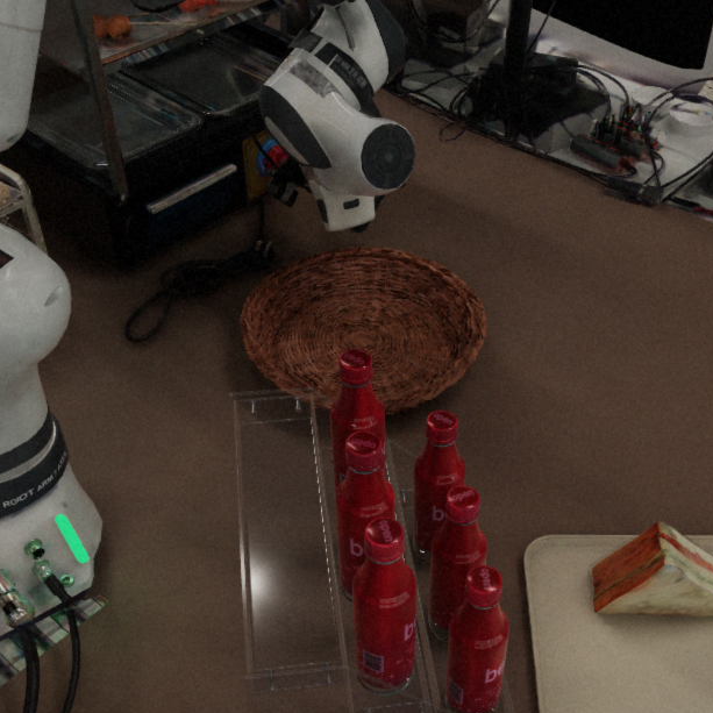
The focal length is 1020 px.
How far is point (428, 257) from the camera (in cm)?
141.5
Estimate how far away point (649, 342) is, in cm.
129.2
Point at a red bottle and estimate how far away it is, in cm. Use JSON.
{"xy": [376, 629], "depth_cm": 77.2}
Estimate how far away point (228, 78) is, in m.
1.56
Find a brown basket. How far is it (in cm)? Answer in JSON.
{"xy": [410, 357], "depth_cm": 124.0}
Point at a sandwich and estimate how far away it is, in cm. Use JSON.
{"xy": [635, 580], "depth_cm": 94.0}
